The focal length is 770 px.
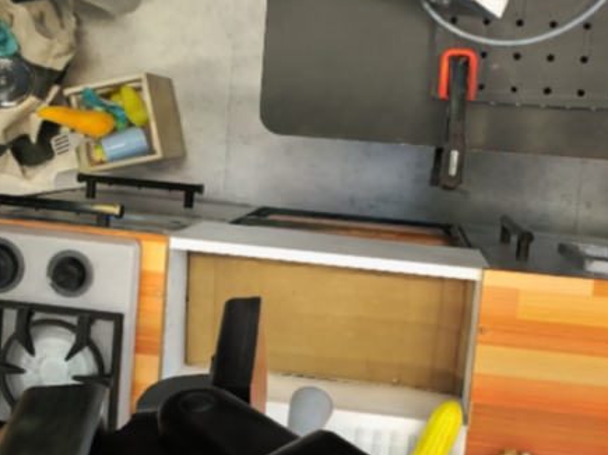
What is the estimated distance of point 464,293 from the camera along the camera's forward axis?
2.781 feet

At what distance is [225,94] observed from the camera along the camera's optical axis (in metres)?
1.340

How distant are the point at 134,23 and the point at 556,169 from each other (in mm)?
765

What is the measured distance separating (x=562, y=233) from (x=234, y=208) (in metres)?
0.554

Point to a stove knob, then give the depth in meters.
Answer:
(4,261), 0.797 meters

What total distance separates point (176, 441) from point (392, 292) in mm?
767

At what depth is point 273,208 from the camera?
1.323m

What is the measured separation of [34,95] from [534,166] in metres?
0.851

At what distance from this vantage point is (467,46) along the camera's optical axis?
1.970ft

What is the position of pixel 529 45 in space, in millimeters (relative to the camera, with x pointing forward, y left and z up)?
(594, -174, 141)

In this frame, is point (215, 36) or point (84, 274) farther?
point (215, 36)

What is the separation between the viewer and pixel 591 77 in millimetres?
591

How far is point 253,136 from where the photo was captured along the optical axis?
1.343 meters

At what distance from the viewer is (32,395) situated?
10.8 centimetres

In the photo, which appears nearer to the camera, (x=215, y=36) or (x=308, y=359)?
(x=308, y=359)

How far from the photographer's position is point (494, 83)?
601 millimetres

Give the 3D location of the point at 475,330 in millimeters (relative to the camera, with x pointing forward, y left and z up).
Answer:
(796, -177, -106)

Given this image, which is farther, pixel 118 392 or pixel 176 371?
pixel 176 371

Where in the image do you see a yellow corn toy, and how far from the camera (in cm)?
(446, 434), 75.4 cm
